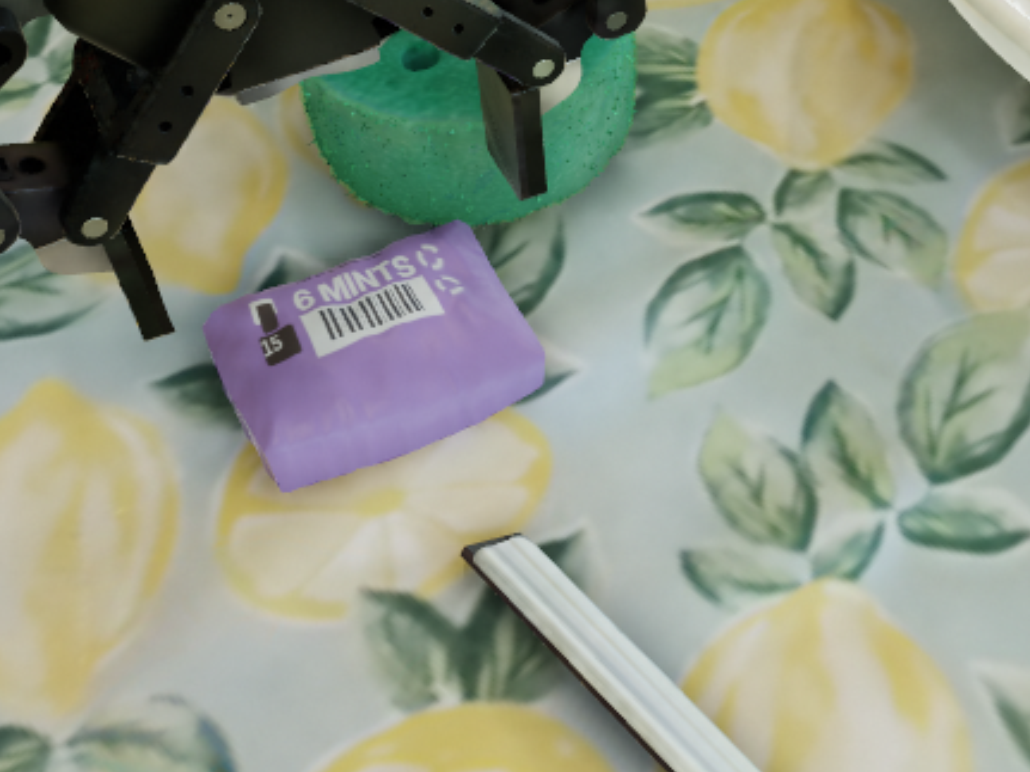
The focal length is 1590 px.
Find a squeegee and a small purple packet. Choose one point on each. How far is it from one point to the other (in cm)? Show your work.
Squeegee: at (646, 720), depth ~ 33.4 cm
Small purple packet: at (376, 335), depth ~ 39.7 cm
Difference in the image plane ~ 10.5 cm
Depth difference = 39.7 - 33.4 = 6.3 cm
Distance = sqrt(difference in the image plane**2 + depth difference**2) = sqrt(10.5**2 + 6.3**2) = 12.2 cm
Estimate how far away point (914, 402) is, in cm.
40.6
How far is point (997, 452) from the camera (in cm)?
39.6
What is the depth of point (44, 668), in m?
0.356
